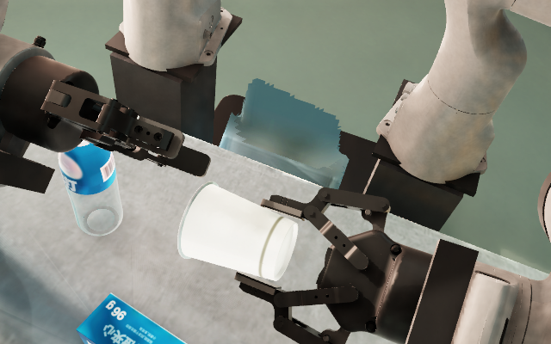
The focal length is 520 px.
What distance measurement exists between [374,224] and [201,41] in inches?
23.40

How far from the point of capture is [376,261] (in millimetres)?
412

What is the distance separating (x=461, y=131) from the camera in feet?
2.439

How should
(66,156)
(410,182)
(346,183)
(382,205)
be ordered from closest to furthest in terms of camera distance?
(382,205) → (66,156) → (410,182) → (346,183)

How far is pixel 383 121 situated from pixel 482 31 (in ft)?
0.876

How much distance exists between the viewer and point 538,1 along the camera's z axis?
1.882ft

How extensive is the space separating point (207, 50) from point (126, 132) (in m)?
0.577

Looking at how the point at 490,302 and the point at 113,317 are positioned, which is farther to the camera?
the point at 113,317

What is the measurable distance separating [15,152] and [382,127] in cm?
58.0

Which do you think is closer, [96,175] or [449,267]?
[449,267]

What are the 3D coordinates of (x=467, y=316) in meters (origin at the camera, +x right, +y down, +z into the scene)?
(0.119, 0.089, 0.322)

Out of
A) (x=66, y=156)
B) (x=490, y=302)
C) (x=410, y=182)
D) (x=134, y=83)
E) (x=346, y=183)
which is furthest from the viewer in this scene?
(x=346, y=183)

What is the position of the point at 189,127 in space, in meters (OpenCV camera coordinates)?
(-0.168, -0.087, 1.017)

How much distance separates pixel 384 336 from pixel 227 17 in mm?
755

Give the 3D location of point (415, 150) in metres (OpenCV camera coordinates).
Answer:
(0.215, -0.034, 0.799)

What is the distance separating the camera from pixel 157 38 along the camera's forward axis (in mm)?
853

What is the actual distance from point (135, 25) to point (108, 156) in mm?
348

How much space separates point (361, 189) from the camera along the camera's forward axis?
1505 mm

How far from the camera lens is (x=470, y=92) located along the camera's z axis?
2.263 ft

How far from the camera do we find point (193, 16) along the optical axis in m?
0.849

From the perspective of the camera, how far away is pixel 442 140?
763 mm

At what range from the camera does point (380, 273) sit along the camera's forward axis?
40.9 cm

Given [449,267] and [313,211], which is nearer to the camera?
[449,267]
